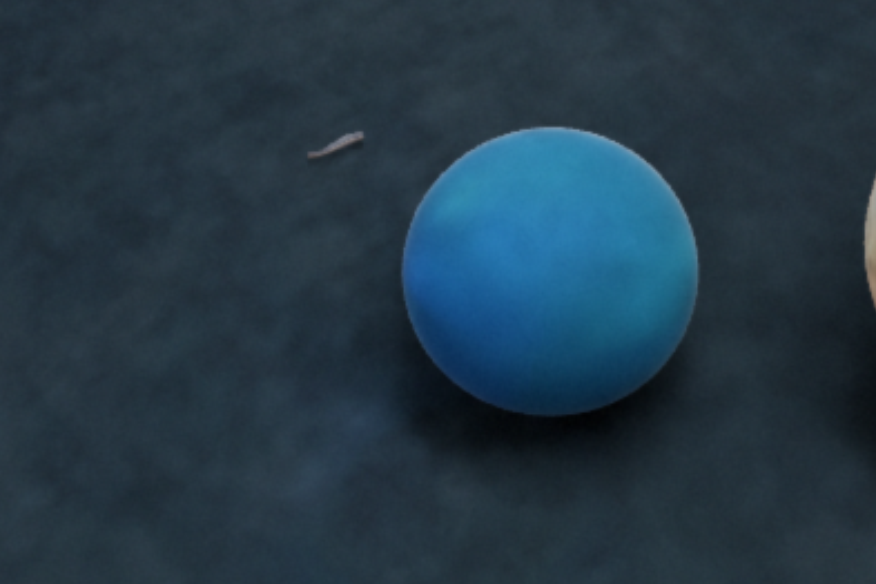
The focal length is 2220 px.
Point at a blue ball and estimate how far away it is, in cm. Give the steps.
Pixel: (569, 306)
Endpoints: (419, 337), (681, 206)
Size in the image = sqrt((681 - 419)^2 + (337 - 206)^2) = 293 px
Real size ≈ 4.9 cm
Distance = focal length * real size / size in the image = 2220 * 4.9 / 293 = 37.1 cm
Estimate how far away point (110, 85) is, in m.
0.467
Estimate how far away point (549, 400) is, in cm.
36.8
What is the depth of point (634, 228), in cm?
36.2
